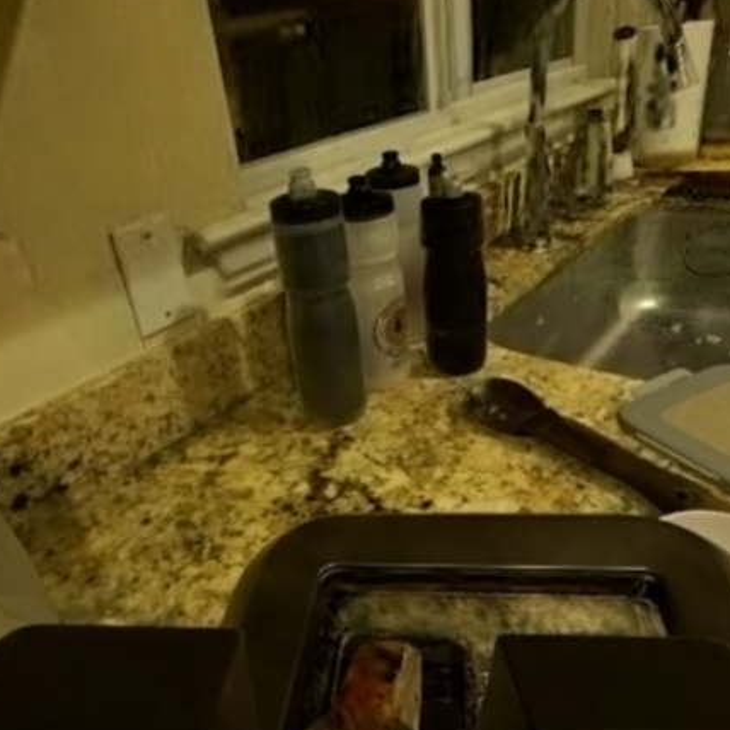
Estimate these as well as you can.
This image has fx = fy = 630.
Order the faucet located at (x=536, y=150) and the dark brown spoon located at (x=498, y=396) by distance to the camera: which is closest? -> the dark brown spoon
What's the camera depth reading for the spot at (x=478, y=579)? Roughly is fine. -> 22 centimeters
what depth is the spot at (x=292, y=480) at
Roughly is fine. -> 60 centimeters
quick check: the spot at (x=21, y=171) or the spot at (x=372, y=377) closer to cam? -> the spot at (x=21, y=171)
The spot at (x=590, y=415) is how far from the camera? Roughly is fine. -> 64 centimeters
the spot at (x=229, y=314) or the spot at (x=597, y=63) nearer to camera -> the spot at (x=229, y=314)
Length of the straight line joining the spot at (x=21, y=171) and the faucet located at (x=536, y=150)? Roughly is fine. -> 79 centimeters
